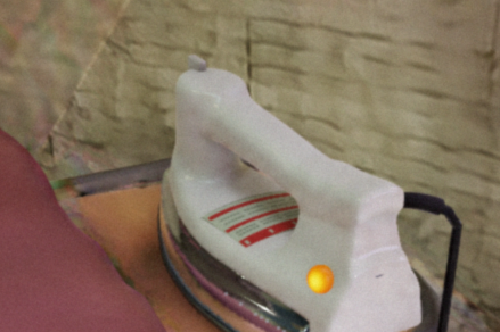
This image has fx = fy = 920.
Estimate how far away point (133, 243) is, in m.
0.626
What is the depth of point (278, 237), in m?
0.545
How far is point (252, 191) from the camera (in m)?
0.594
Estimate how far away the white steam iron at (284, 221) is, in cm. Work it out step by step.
Real size: about 12.3 cm
Edges: (219, 330), (324, 155)
Size in the image = sqrt((324 - 219)^2 + (330 - 155)^2) = 204 px
Distance from the camera = focal length * real size / size in the image = 920 * 12.3 / 204 = 55.5 cm
